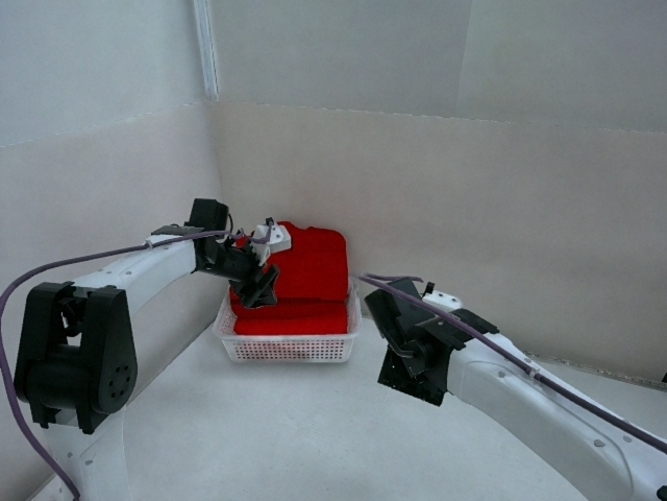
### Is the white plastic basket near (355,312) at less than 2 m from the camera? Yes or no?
Yes

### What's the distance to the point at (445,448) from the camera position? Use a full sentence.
From the lens, the point at (445,448) is about 0.766 m away.

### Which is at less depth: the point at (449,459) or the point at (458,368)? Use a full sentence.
Between the point at (449,459) and the point at (458,368), the one that comes first in depth is the point at (458,368).

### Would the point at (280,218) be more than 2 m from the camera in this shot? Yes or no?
No

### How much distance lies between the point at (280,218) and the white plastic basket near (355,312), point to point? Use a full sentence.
distance from the point at (280,218) to the white plastic basket near (355,312) is roughly 0.334 m

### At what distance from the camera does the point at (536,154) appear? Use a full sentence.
The point at (536,154) is at a depth of 0.806 m.

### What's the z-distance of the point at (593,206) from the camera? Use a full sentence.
The scene depth at the point at (593,206) is 0.815 m.

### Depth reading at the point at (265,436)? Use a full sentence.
Seen from the camera, the point at (265,436) lies at a depth of 0.783 m.

